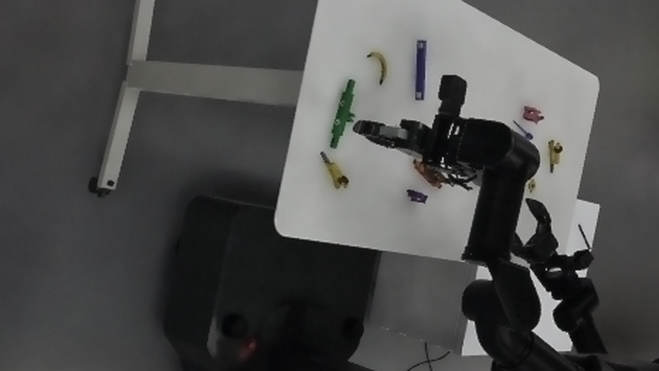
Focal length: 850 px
Prompt: What's the distance to the green beam seen at (346, 108) from the camera position?
[a] 267 cm [b] 171 cm [c] 418 cm
Response: b

Prompt: What's the camera depth reading for the spot at (13, 159)?
[a] 114 cm [b] 206 cm
Response: b

Prompt: What distance is the spot at (359, 255) from the camera at?
[a] 255 cm [b] 543 cm [c] 1159 cm [d] 2471 cm
Response: a

Prompt: Say which is more distant from the camera: the spot at (386, 292) or the spot at (574, 332).
[a] the spot at (574, 332) [b] the spot at (386, 292)
Response: b

Prompt: Would the spot at (377, 237) be more than 80 cm from the camera in this shot?
[a] No [b] Yes
Response: b

